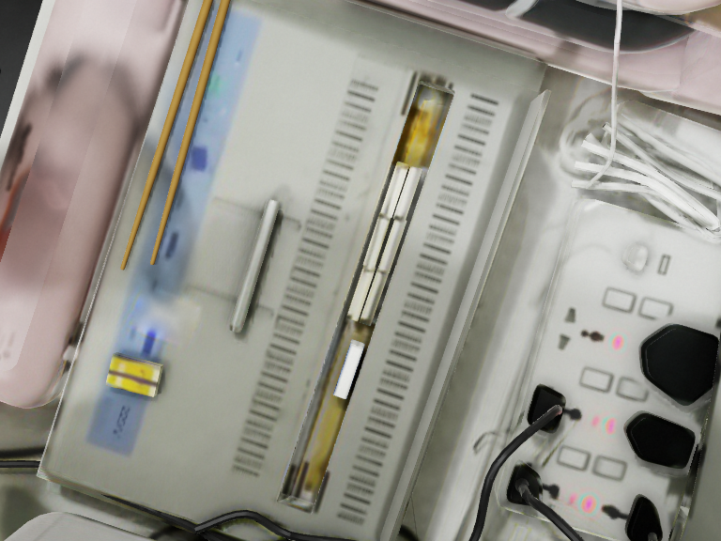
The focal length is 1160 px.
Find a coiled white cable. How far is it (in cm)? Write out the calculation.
Position in the image: (712, 221)
Edge pixels: (625, 170), (718, 219)
Size in pixels = sqrt((718 - 625)^2 + (219 - 170)^2) = 105 px
Real size: about 6.8 cm
Distance = focal length * real size / size in pixels = 1160 * 6.8 / 105 = 75.1 cm
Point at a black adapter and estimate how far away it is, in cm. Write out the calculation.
Position in the image: (684, 364)
Edge pixels: (666, 395), (688, 326)
Size in pixels = sqrt((688 - 666)^2 + (395 - 326)^2) = 72 px
Real size: about 4.8 cm
Distance = focal length * real size / size in pixels = 1160 * 4.8 / 72 = 77.3 cm
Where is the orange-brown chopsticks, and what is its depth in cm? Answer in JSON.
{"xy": [166, 126], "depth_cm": 78.9}
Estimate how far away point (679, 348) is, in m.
0.772
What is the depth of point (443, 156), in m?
0.776
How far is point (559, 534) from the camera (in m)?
0.832
